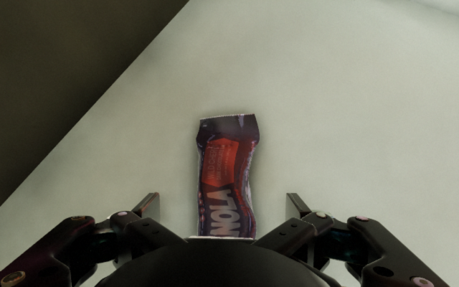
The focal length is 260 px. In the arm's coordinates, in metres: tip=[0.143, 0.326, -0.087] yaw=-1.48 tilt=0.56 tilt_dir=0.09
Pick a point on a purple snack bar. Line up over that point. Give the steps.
Purple snack bar: at (216, 186)
Spot straight below the gripper: (223, 201)
Offset right in the picture ≈ -0.005 m
Offset up in the picture ≈ 0.011 m
Picture right, in the arm's axes = (cos(yaw), sin(yaw)) = (cos(-1.48), sin(-1.48)) = (0.091, -0.996)
Picture up, in the arm's axes = (-sin(yaw), cos(yaw)) = (0.996, 0.091)
Move = offset right × picture right + offset up × picture up = -0.005 × (0.091, -0.996) + 0.011 × (0.996, 0.091) = (0.011, 0.006) m
Target = tip + move = (0.143, 0.326) + (0.011, 0.006) = (0.154, 0.332) m
Distance to move = √(0.011² + 0.006²) = 0.013 m
Lined up to begin with (within 0.02 m)? 0.013 < 0.02, so yes
